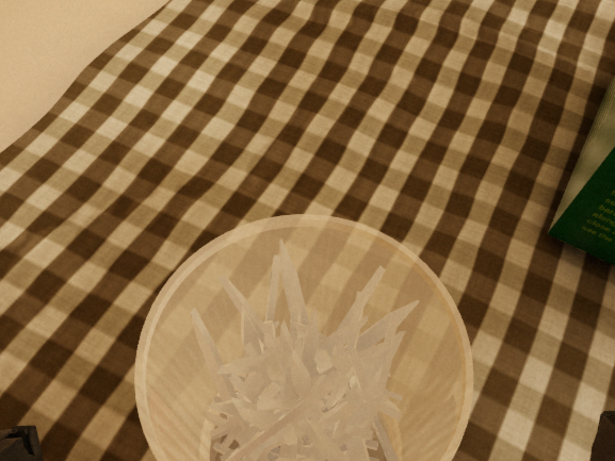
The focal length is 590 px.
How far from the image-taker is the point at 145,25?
0.975 ft

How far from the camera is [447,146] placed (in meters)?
0.251

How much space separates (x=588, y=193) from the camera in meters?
0.197

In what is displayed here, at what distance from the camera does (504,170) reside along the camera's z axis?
0.798ft

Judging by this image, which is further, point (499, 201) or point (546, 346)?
point (499, 201)

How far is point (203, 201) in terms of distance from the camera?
0.236 m

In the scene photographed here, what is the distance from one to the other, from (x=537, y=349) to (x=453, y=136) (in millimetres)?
98

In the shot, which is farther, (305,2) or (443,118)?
(305,2)

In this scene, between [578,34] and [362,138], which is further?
[578,34]

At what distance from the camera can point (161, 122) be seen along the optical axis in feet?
0.856

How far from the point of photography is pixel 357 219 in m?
0.231

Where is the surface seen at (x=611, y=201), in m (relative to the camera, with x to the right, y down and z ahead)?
(0.102, -0.010, 0.195)

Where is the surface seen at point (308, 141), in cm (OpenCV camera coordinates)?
(0.0, -3.8, 25.2)

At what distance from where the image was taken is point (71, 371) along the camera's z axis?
199mm

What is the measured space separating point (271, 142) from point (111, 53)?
9.8 centimetres

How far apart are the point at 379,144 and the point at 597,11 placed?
13.4 centimetres

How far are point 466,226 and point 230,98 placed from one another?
0.119 metres
